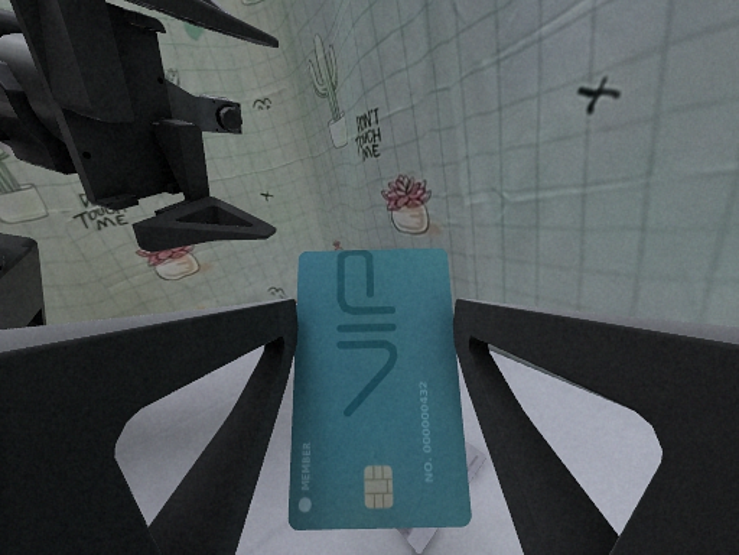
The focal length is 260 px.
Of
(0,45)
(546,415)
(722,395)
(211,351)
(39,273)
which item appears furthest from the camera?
(39,273)

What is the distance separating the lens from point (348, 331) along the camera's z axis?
0.293ft

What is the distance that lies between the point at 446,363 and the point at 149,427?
423 mm

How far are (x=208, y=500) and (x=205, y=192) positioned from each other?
0.218m

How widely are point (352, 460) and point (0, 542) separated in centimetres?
7.5

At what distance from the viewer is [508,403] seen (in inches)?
2.53

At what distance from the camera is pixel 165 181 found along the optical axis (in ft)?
0.643

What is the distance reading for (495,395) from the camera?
0.066m

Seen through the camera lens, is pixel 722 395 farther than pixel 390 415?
No

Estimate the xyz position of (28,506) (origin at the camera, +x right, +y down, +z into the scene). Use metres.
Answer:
(-0.028, 0.018, 0.021)

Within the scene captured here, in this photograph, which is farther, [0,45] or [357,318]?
[0,45]

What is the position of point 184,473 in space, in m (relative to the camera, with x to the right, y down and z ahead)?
(-0.183, 0.193, 0.257)

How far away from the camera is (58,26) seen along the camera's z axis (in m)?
0.113

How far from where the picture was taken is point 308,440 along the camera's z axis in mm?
82

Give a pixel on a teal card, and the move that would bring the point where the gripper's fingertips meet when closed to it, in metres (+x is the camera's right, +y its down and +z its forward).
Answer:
[384,431], offset (0.003, 0.035, -0.007)

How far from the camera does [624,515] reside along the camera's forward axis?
6.45 inches

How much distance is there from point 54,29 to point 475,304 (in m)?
0.207

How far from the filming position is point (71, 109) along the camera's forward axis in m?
0.129
